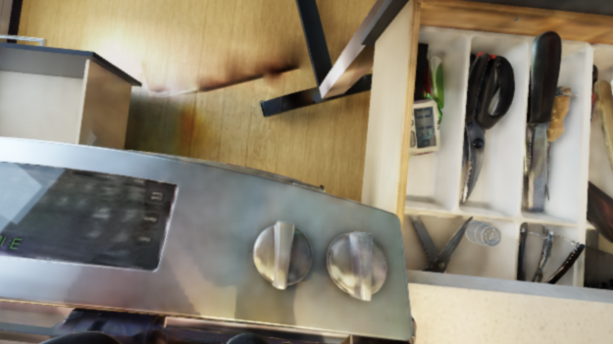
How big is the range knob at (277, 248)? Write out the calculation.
Real span ≈ 5.3 cm
Endpoints: (261, 232), (304, 276)
Span in the image = √((304 - 261)² + (276 - 232)²) = 62 px
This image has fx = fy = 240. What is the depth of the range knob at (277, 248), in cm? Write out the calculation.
Depth = focal length · real span / span in the image = 240 · 5.3 / 62 = 20.5 cm
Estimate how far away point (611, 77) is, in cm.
39.6
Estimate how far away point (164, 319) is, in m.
0.213
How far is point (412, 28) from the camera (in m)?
0.316
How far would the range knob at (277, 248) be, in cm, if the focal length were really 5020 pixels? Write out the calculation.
Depth = focal length · real span / span in the image = 5020 · 5.3 / 62 = 429.1 cm
